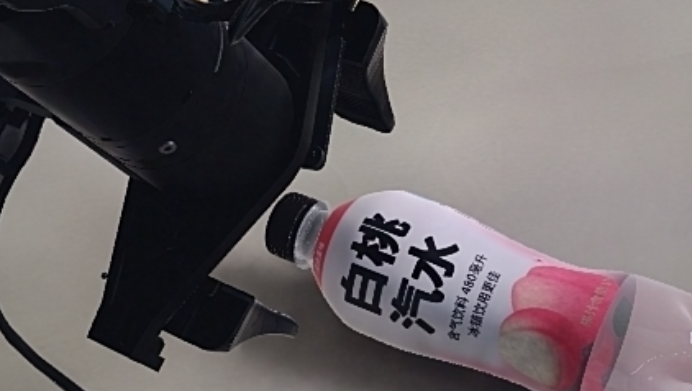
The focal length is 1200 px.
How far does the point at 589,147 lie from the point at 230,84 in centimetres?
33.1

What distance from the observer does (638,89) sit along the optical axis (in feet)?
2.240

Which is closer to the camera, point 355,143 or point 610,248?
point 610,248

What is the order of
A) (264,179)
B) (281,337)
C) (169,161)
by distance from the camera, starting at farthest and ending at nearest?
(281,337) → (264,179) → (169,161)

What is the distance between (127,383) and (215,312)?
0.152 meters

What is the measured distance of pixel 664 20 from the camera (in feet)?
2.395

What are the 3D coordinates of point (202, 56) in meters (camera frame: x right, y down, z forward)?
(-0.042, -0.041, 0.348)

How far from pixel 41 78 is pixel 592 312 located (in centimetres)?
25.3

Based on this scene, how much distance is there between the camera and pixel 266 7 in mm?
330

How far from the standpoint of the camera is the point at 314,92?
0.405m

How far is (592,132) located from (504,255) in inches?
6.93

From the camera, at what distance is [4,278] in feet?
1.959

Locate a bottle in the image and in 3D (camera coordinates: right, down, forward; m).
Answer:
[512,312], at (0.068, 0.048, 0.493)

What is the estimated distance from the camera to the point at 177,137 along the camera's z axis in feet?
1.173

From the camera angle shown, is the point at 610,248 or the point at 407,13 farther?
the point at 407,13

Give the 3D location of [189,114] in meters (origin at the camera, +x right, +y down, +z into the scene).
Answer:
(-0.046, -0.024, 0.353)

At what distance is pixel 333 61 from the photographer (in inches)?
16.53

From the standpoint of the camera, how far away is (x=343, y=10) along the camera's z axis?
434 millimetres
